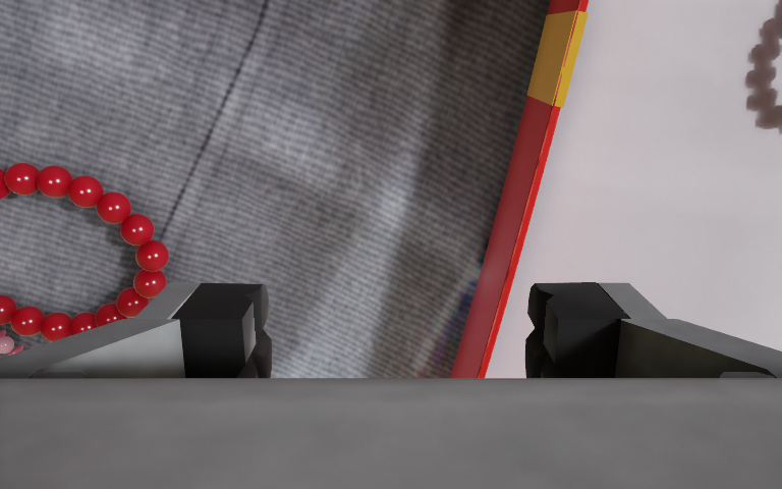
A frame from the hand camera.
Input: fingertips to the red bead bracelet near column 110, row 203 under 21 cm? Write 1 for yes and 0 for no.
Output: 1
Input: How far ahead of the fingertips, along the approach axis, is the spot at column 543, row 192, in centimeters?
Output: It's 9.0 cm.
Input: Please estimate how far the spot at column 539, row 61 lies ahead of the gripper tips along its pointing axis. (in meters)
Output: Roughly 0.085 m ahead of the tips.
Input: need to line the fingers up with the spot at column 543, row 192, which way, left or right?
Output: Right for the spot at column 543, row 192.
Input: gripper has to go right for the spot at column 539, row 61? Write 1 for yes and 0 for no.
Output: 1
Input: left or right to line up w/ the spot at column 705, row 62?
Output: Right!
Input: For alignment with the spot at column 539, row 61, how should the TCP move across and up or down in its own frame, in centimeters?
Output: It's 4.0 cm right and 4.1 cm up in the gripper's frame.
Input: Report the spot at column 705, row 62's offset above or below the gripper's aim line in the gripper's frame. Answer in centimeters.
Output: It's 4.0 cm up.
